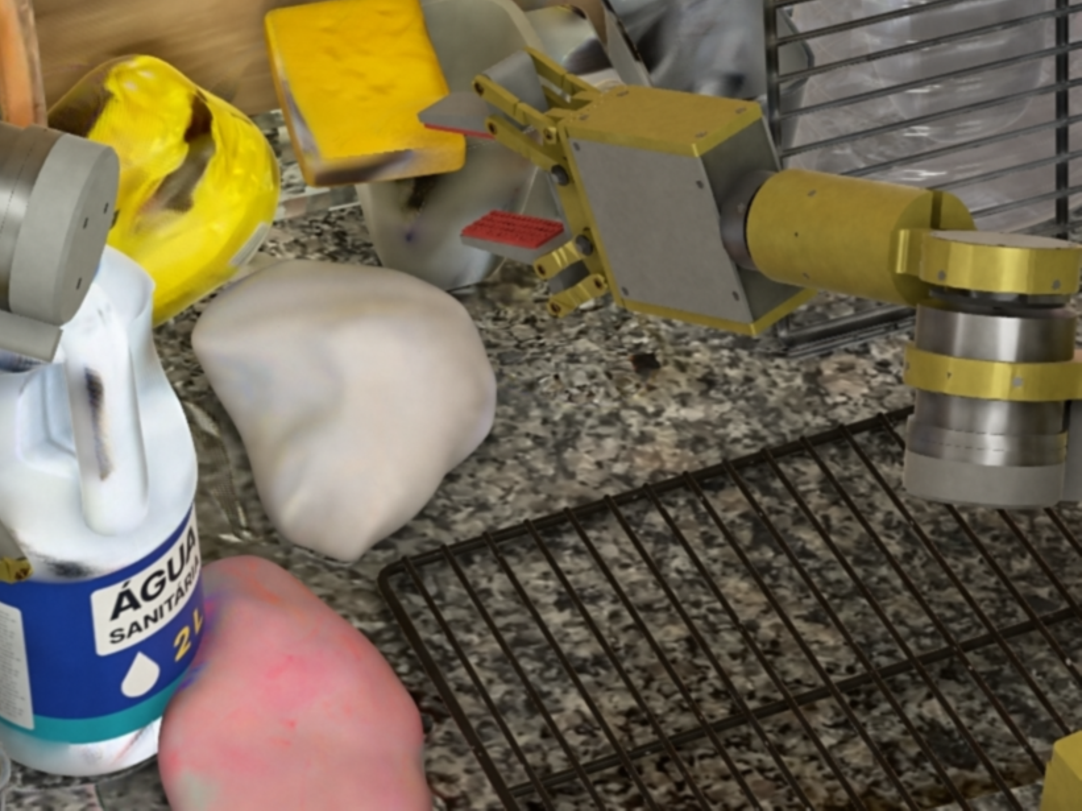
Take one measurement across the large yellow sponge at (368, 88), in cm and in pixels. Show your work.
Real size ≈ 7.9 cm
Endpoints: (279, 103), (443, 77)
Apparent size = √((443 - 279)² + (103 - 77)²) = 166 px
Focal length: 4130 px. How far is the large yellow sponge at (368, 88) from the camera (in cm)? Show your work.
Distance = focal length · real size / apparent size = 4130 · 7.9 / 166 = 196.5 cm
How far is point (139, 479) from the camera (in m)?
1.709
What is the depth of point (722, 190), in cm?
172.5
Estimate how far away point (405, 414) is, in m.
1.915
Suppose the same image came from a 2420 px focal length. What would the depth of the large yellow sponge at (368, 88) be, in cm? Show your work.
Distance = focal length · real size / apparent size = 2420 · 7.9 / 166 = 115.2 cm
